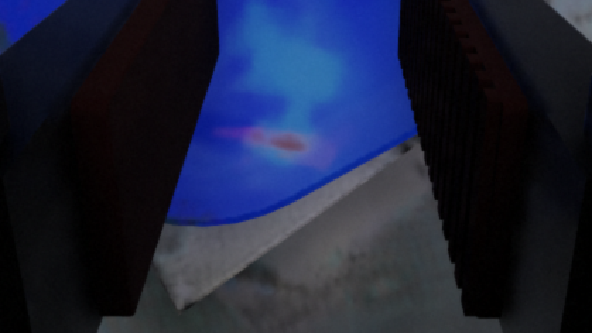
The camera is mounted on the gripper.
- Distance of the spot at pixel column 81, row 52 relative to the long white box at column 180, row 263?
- The distance of the long white box at column 180, row 263 from the spot at pixel column 81, row 52 is about 0.08 meters.
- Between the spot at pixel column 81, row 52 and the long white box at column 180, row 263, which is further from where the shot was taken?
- Between the long white box at column 180, row 263 and the spot at pixel column 81, row 52, the greater distance from the camera belongs to the long white box at column 180, row 263.
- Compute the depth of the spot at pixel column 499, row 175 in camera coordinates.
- The camera sees the spot at pixel column 499, row 175 at a depth of 0.06 meters.
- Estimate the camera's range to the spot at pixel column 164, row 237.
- Along the camera's viewing axis, the spot at pixel column 164, row 237 is 0.14 meters out.
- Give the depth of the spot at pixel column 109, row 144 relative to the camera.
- Along the camera's viewing axis, the spot at pixel column 109, row 144 is 0.06 meters out.
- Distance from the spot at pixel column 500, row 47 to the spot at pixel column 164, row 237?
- A straight line from the spot at pixel column 164, row 237 to the spot at pixel column 500, row 47 would be 0.09 meters long.
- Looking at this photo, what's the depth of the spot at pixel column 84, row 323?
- The spot at pixel column 84, row 323 has a depth from the camera of 0.07 meters.
